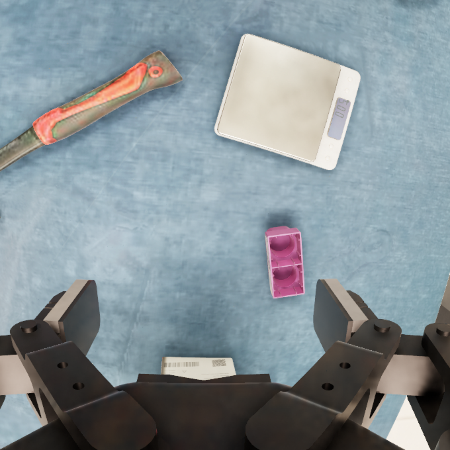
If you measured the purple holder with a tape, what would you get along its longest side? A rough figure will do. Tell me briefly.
It's about 3 inches long.

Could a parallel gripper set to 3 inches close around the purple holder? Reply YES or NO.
YES

